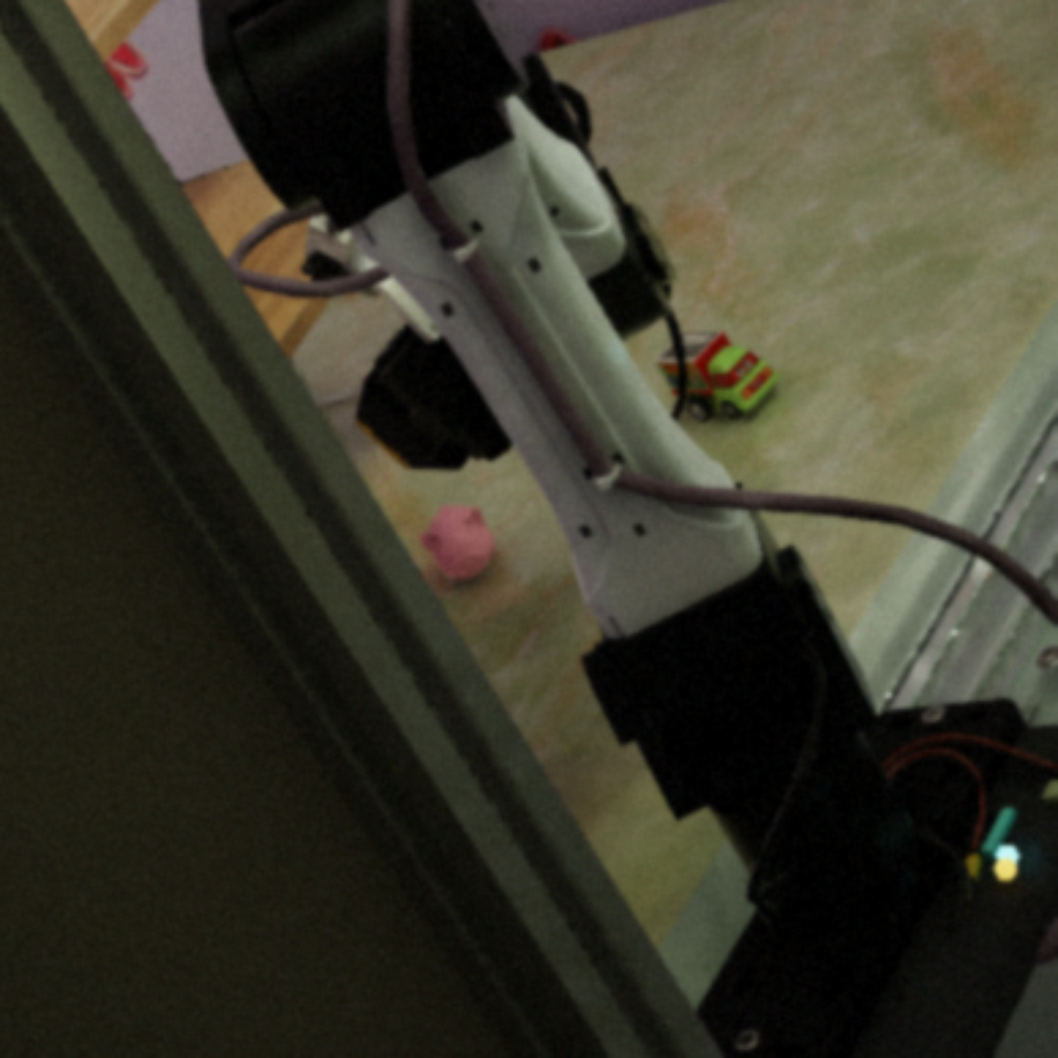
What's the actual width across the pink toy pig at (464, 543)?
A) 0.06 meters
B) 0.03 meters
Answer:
B) 0.03 meters
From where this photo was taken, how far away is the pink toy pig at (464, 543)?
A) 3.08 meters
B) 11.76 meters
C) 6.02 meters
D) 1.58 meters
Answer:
D) 1.58 meters
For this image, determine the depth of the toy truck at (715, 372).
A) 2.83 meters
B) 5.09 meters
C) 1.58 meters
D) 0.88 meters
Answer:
C) 1.58 meters
